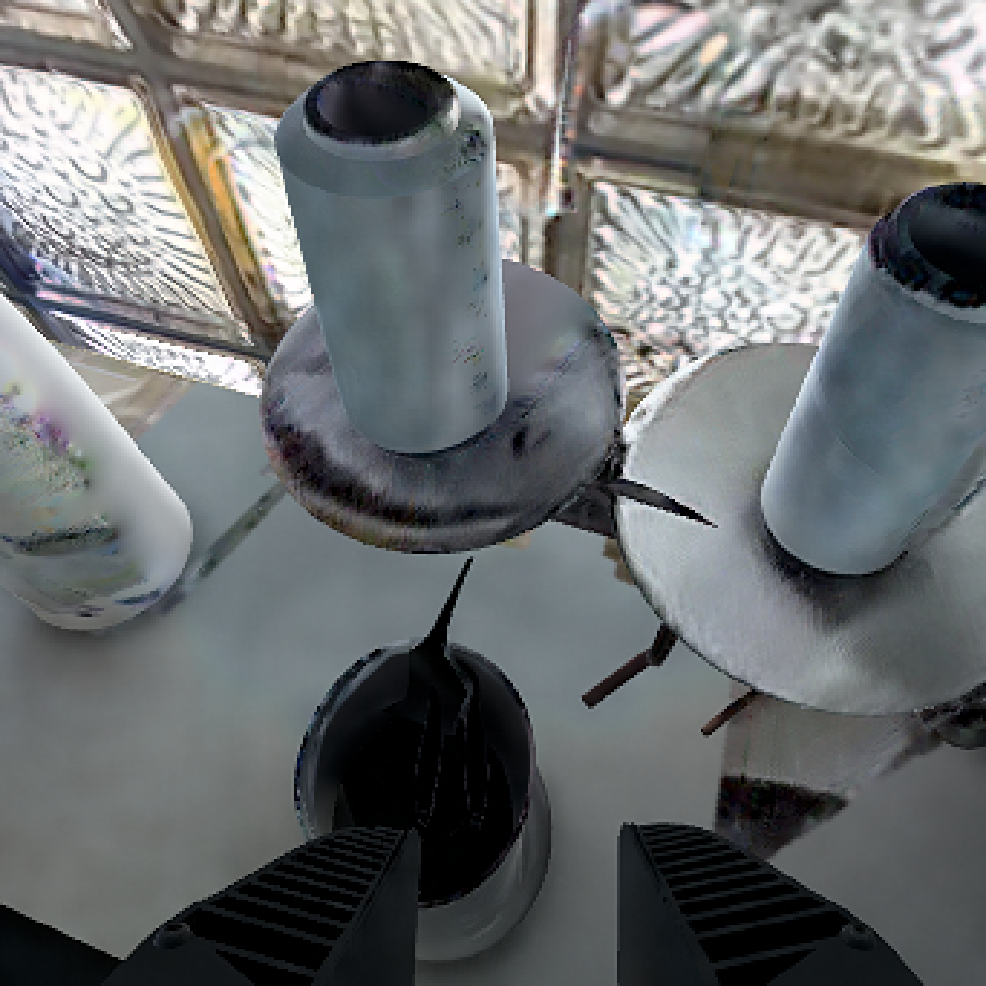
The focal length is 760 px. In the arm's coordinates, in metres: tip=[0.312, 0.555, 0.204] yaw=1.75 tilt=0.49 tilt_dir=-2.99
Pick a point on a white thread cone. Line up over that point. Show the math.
White thread cone: at (875, 419)
Going straight down, the gripper lands at: (518, 935)
Gap right in the image ~ 0.073 m
Gap up in the image ~ 0.082 m
Image right, in the arm's axes = (cos(yaw), sin(yaw)) = (cos(1.75), sin(1.75)) = (-0.178, 0.984)
Image up, in the arm's axes = (-sin(yaw), cos(yaw)) = (-0.984, -0.178)
Move = gap right * image right + gap up * image up = 0.073 * (-0.178, 0.984) + 0.082 * (-0.984, -0.178) = (-0.094, 0.057) m
Target = tip + move = (0.312, 0.555) + (-0.094, 0.057) = (0.218, 0.612) m
Distance to move = sqrt((-0.094)**2 + 0.057**2) = 0.110 m
Lined up before moving (within 0.02 m)? 0.110 >= 0.02, so no
